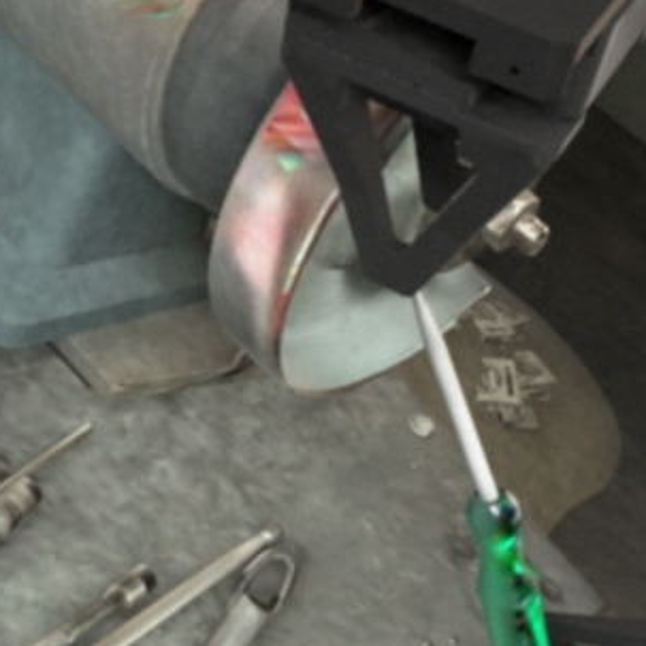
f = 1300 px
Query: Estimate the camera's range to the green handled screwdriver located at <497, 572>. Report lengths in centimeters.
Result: 41.8 cm
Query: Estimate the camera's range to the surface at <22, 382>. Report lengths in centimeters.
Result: 64.6 cm
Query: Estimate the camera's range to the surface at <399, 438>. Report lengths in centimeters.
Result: 73.6 cm
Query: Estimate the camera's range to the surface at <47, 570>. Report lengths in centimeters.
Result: 56.5 cm
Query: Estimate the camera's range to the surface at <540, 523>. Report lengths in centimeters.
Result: 226.3 cm
